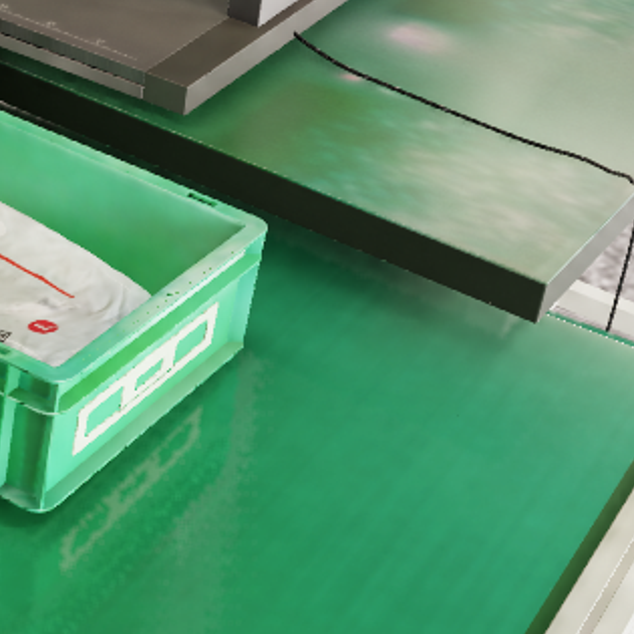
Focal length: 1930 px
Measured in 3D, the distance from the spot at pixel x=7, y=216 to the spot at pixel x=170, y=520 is twenty-eight centimetres.
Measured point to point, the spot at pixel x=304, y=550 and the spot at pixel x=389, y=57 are sixty-two centimetres apart.
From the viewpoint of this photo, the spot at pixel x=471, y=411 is one hundred forty-nine centimetres away.
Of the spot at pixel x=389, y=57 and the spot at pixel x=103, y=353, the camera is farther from the spot at pixel x=389, y=57.
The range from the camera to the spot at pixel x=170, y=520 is one hundred thirty-two centimetres.
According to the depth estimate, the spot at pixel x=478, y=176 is one hundred sixty-two centimetres from the camera.
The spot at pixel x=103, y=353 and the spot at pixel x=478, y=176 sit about forty-eight centimetres from each other.
